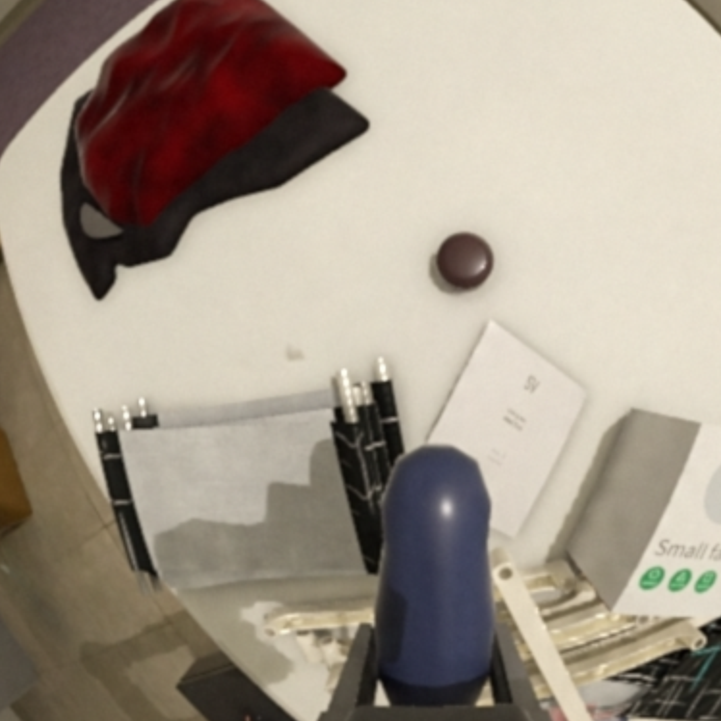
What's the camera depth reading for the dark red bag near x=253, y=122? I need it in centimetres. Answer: 33.7
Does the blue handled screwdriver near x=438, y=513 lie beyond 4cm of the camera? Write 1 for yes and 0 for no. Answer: 1
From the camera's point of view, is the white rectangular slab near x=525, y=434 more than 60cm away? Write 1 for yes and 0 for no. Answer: 0
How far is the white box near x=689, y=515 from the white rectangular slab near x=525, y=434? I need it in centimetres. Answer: 14.0
